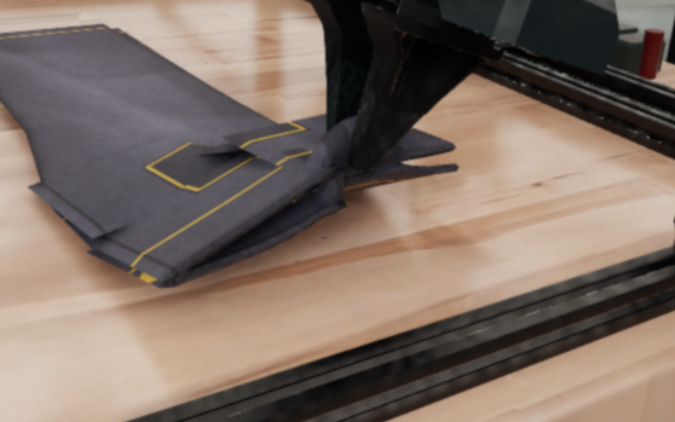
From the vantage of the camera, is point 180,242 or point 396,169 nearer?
point 180,242

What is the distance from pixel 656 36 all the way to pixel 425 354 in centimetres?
48.7

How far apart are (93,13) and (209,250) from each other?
55.7cm

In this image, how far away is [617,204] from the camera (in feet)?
1.508

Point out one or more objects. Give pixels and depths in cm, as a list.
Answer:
- denim trousers [143,129]: 51.0 cm

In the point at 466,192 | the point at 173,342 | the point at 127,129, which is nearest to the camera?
the point at 173,342

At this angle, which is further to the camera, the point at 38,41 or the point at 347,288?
the point at 38,41

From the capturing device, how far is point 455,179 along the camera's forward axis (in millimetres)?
485

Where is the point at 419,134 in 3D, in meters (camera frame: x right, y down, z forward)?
(0.040, -0.037, 0.410)

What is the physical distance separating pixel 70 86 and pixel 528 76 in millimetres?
327

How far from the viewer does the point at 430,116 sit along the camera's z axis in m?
0.585

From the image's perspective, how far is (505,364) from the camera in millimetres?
312

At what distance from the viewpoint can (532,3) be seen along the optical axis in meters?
0.267

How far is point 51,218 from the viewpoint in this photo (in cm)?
42.6

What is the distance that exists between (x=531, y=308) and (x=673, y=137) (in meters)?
0.251

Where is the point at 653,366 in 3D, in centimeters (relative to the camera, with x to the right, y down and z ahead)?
(12.4, 6.1, 32.2)

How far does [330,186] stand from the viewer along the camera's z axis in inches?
14.25

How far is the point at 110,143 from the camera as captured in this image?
1.607ft
